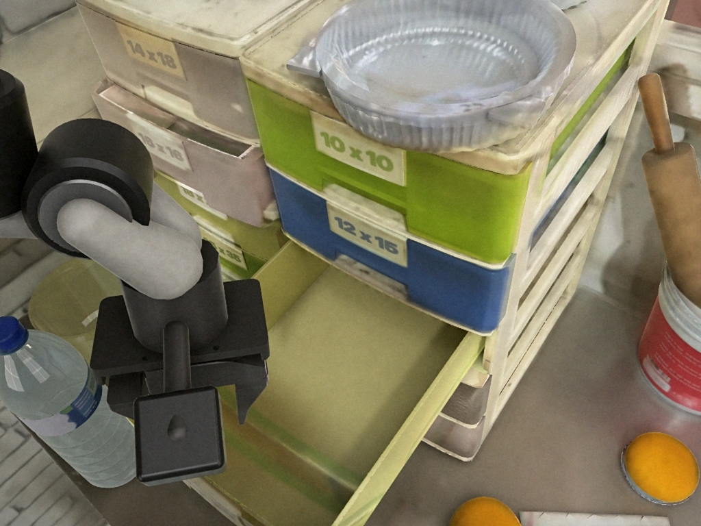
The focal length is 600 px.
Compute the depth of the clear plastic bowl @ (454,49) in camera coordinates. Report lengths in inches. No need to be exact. 18 inches.
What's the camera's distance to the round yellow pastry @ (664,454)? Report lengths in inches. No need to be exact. The round yellow pastry @ (664,454) sits about 28 inches away.
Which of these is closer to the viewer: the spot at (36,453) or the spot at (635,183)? the spot at (635,183)
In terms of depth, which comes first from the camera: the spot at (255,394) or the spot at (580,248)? The closer one is the spot at (255,394).
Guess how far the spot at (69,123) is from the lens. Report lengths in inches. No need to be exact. Roughly 12 inches from the viewpoint.
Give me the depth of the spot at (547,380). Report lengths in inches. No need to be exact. 33 inches or so.
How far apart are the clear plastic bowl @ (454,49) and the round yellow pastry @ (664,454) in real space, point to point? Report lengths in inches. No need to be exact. It's about 22 inches.
